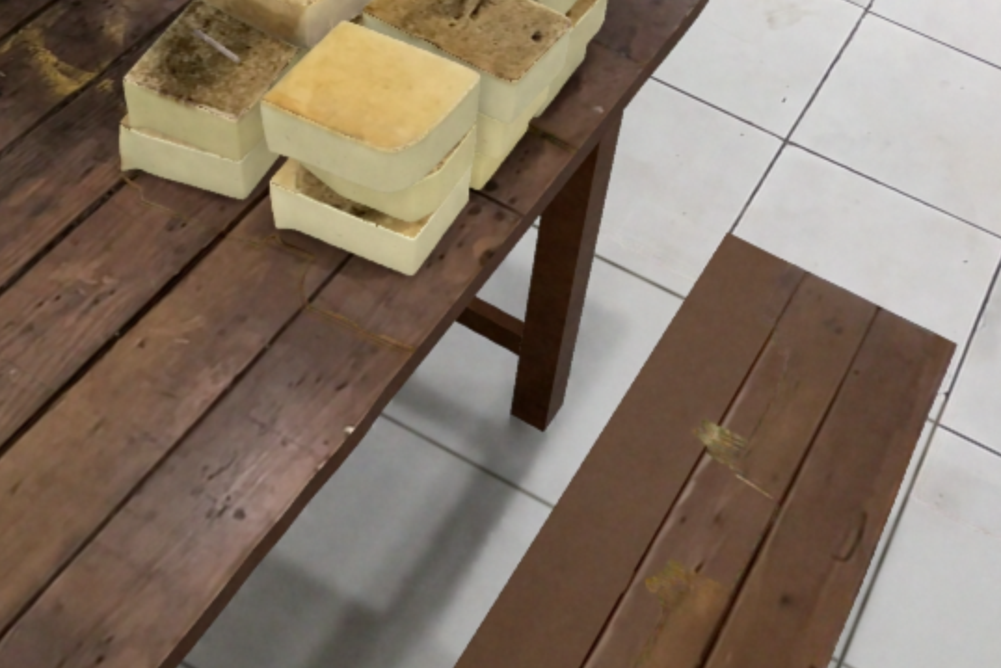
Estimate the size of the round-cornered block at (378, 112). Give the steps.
Physical span ≈ 13.5 cm
Opposite edges: (284, 76), (457, 142)
Apparent span = sqrt((457 - 284)^2 + (142 - 76)^2) = 185 px
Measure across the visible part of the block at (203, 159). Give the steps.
Physical span ≈ 11.6 cm
Opposite edges: (119, 146), (267, 170)
Apparent span = sqrt((267 - 119)^2 + (170 - 146)^2) = 150 px
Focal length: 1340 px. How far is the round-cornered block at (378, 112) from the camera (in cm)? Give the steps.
Depth = focal length * physical span / apparent span = 1340 * 13.5 / 185 = 97.8 cm
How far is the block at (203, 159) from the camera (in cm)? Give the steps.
Depth = focal length * physical span / apparent span = 1340 * 11.6 / 150 = 103.6 cm
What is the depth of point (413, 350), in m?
1.009
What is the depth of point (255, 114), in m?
1.028
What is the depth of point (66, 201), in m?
1.054
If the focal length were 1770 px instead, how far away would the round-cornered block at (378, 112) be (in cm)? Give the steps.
Depth = focal length * physical span / apparent span = 1770 * 13.5 / 185 = 129.2 cm
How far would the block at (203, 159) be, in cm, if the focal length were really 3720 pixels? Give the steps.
Depth = focal length * physical span / apparent span = 3720 * 11.6 / 150 = 287.7 cm
